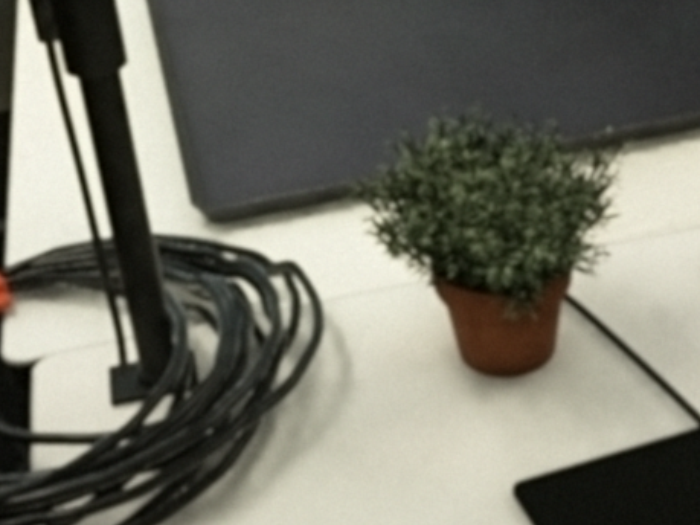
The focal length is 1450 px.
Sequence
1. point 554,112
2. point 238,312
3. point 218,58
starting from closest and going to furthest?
point 238,312
point 554,112
point 218,58

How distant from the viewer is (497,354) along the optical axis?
88.9 cm

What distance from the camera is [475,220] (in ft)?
2.688

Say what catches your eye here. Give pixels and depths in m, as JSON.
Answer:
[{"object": "cable coil", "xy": [194, 414], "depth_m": 0.842}, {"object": "potted plant", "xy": [499, 278], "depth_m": 0.815}]

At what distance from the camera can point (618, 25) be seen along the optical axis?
1.340m

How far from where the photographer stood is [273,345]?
0.879 meters

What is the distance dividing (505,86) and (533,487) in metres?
0.531

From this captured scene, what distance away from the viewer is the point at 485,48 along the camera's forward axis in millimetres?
1330

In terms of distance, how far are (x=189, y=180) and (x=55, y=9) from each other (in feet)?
1.184

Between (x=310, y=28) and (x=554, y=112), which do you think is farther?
(x=310, y=28)

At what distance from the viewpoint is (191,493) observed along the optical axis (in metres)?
0.823

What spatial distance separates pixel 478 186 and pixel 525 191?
1.11 inches

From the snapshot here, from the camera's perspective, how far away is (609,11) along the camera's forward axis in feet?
4.490

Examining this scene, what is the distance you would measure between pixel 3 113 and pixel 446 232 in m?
2.449

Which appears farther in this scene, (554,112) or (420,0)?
(420,0)

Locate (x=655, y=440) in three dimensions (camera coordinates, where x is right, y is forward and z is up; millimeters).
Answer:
(175, 831, -102)

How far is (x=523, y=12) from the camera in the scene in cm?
138.8

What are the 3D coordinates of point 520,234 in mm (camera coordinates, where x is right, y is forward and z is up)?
(95, 804, 16)
